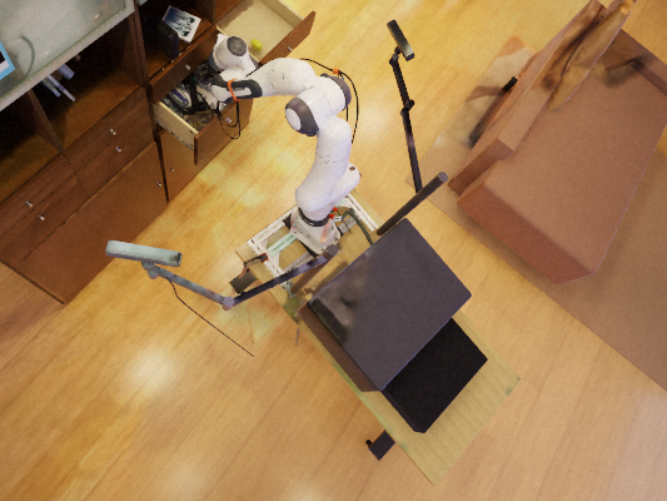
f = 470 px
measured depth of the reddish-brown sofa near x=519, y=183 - 2.79 metres
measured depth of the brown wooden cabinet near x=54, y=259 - 1.86 metres
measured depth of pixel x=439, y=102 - 3.32 metres
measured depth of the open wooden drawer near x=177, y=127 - 1.81 metres
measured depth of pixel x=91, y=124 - 1.50 metres
